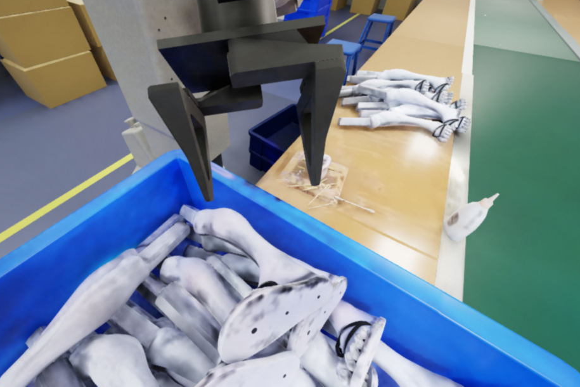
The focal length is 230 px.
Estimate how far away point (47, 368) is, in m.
0.208
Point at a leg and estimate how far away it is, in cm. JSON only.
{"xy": [269, 316], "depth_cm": 15.1}
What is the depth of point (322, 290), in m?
0.177
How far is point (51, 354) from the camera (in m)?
0.200
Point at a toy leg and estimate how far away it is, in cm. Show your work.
Pixel: (118, 284)
Opposite edges: (80, 294), (104, 322)
Span in the image = √((104 − 80)² + (322 − 294)²) = 37 px
Real span ≈ 3.7 cm
Distance = focal length × real span / span in the image = 230 × 3.7 / 37 = 23.0 cm
